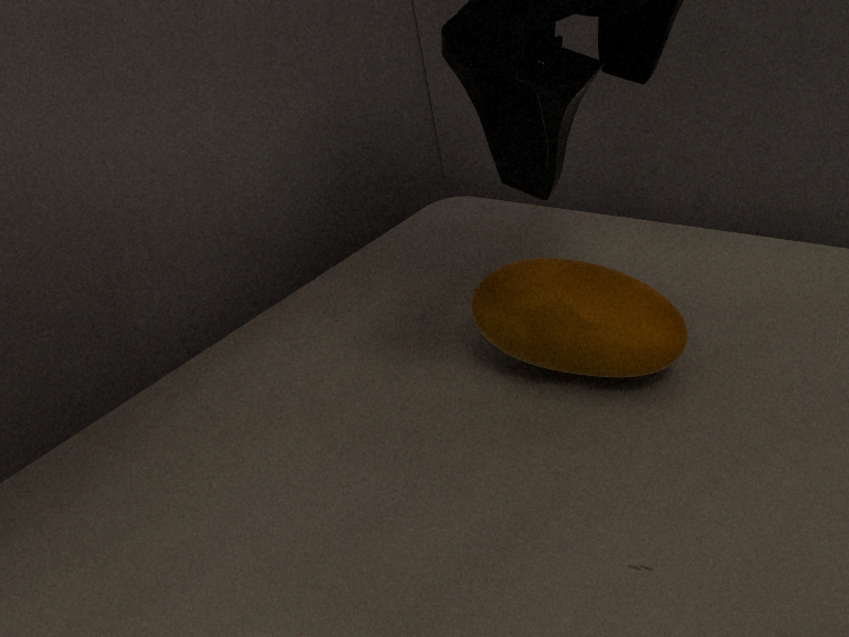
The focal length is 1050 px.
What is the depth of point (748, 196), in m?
0.642
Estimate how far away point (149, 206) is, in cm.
56.1
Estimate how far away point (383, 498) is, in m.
0.465
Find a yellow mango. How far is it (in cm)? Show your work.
Pixel: (540, 313)
Edge pixels: (472, 296), (687, 339)
Span in pixels = sqrt((687 - 472)**2 + (339 - 296)**2) = 219 px
Physical span ~ 11.2 cm
Depth = focal length * physical span / span in pixels = 1050 * 11.2 / 219 = 53.7 cm
